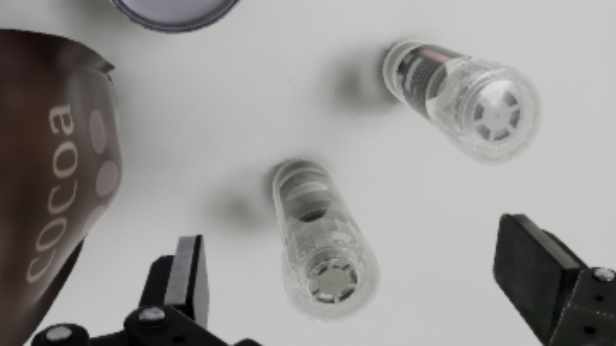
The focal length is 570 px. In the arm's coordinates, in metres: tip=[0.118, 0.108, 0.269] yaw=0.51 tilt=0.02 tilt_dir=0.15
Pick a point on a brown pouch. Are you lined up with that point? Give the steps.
Brown pouch: at (12, 165)
Spot straight below the gripper: (283, 96)
Offset right in the image ~ -0.125 m
Offset up in the image ~ 0.012 m, after correcting for the viewing angle (in raw pixels, the point is below the landing spot)
Image right, in the arm's axes = (cos(yaw), sin(yaw)) = (cos(0.51), sin(0.51)) = (0.873, 0.488)
Image up, in the arm's axes = (-sin(yaw), cos(yaw)) = (-0.488, 0.873)
Move = offset right * image right + offset up * image up = -0.125 * (0.873, 0.488) + 0.012 * (-0.488, 0.873) = (-0.115, -0.051) m
Target = tip + move = (0.118, 0.108) + (-0.115, -0.051) = (0.003, 0.057) m
Length of the move = sqrt((-0.115)**2 + (-0.051)**2) = 0.126 m
Lined up (within 0.02 m)? 0.126 >= 0.02, so no
